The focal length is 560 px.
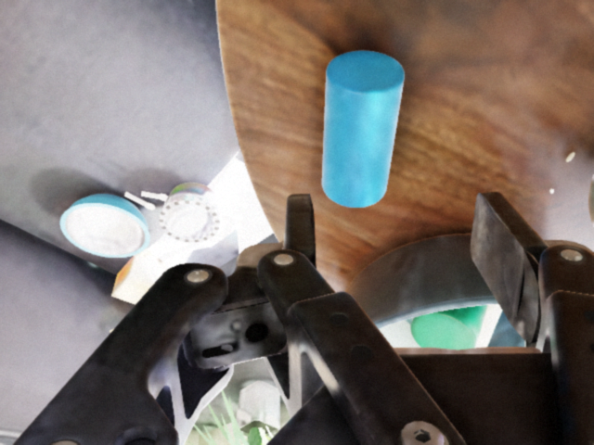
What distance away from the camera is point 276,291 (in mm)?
111

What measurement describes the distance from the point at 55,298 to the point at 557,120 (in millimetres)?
1304

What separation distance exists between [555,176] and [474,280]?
7.1 cm

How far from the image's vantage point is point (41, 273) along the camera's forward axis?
133.4 cm

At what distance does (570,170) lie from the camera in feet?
0.877

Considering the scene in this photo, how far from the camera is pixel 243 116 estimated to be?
242 millimetres

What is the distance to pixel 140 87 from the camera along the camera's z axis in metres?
1.058

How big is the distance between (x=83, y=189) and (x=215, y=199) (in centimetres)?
30.1

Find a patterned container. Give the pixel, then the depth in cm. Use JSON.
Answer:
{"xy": [186, 219], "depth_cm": 130.3}

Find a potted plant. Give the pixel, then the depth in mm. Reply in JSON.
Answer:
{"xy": [255, 398], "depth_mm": 1419}

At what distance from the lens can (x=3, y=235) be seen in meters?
1.309

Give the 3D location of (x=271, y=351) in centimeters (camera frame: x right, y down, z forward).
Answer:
(-0.6, 2.9, 12.4)

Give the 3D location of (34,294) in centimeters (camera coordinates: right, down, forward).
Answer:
(-60.9, 16.7, 129.6)

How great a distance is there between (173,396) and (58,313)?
1340 millimetres

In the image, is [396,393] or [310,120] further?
[310,120]

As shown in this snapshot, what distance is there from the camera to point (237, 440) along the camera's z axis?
4.007 ft

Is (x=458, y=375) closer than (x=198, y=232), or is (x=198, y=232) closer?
(x=458, y=375)

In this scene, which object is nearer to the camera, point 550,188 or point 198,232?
point 550,188

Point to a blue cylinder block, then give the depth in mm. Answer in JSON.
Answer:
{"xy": [353, 112], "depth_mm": 206}

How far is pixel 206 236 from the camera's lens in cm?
126.5
